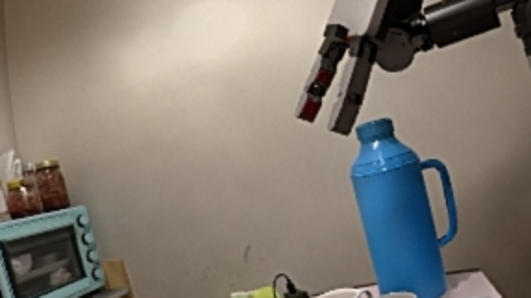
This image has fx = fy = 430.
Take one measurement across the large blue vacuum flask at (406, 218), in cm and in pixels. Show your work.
True size ≈ 18.8 cm
Edge pixels: (364, 229), (455, 206)
Size in pixels = √((455 − 364)² + (229 − 206)²) = 94 px
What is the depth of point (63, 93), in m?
1.42
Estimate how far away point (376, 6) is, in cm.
66.2
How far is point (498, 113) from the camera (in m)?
1.17
